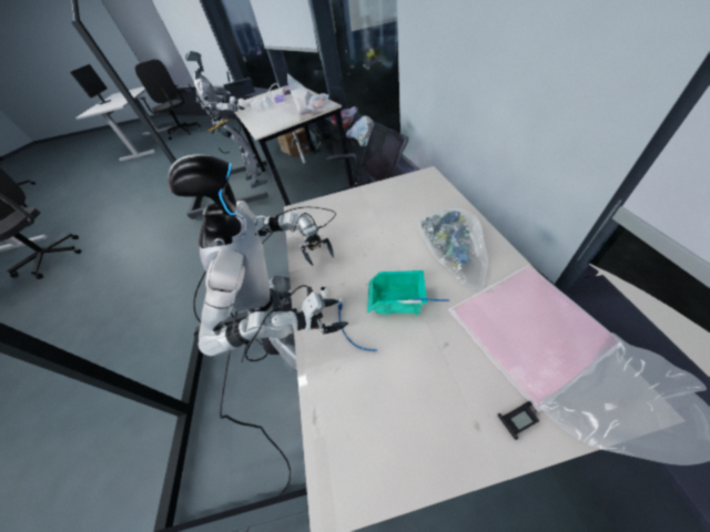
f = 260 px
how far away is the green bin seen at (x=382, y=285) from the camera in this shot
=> approx. 87 cm
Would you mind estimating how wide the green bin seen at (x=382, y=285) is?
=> approx. 18 cm
